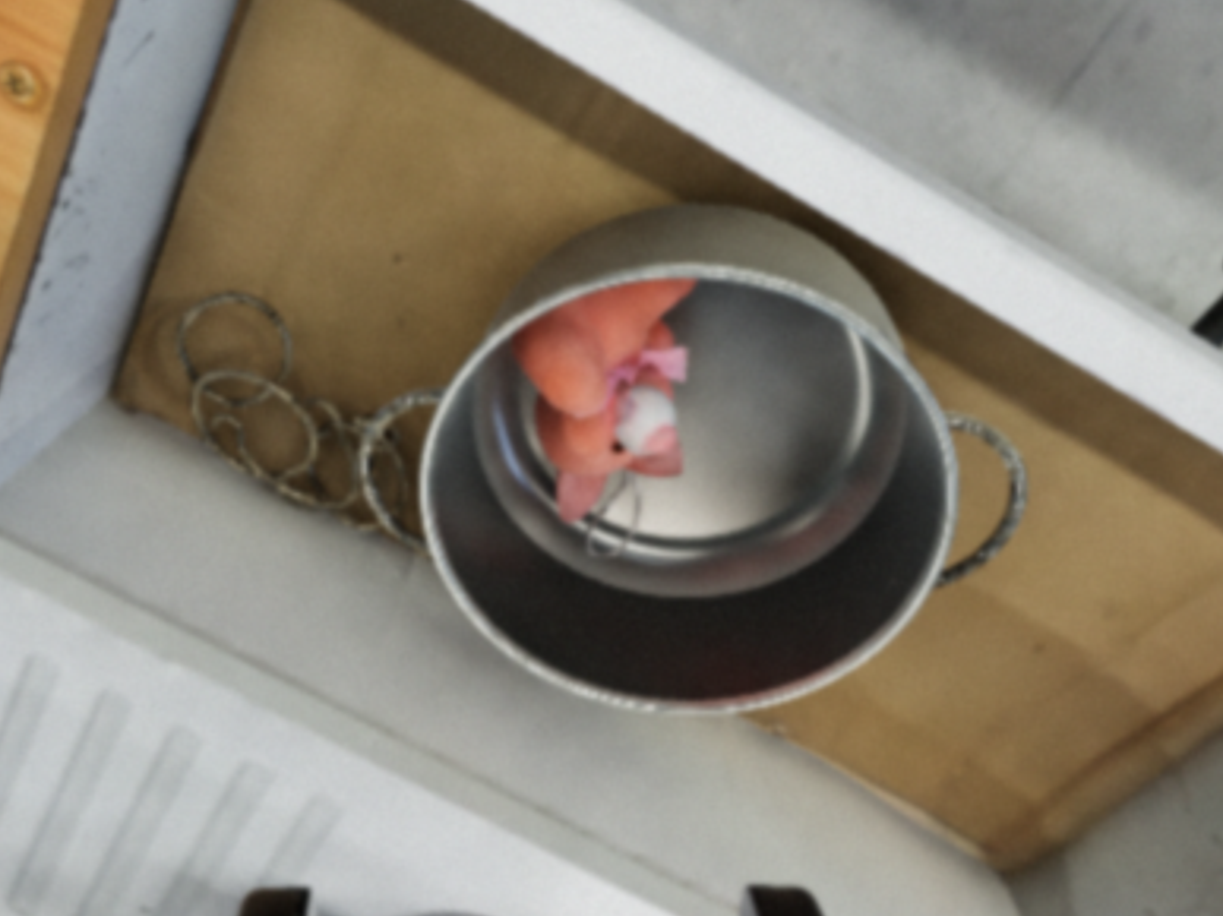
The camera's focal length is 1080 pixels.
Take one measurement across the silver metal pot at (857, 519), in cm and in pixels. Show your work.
True span: about 12.1 cm
Edge pixels: (499, 650), (881, 304)
Apparent span = sqrt((881 - 499)^2 + (650 - 304)^2) = 515 px
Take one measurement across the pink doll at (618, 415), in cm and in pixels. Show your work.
True span: about 3.5 cm
Edge pixels: (534, 409), (676, 420)
Apparent span = sqrt((676 - 534)^2 + (420 - 409)^2) = 142 px
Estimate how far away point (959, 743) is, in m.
0.35
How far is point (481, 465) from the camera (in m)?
0.30
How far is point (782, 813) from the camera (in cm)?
32.2
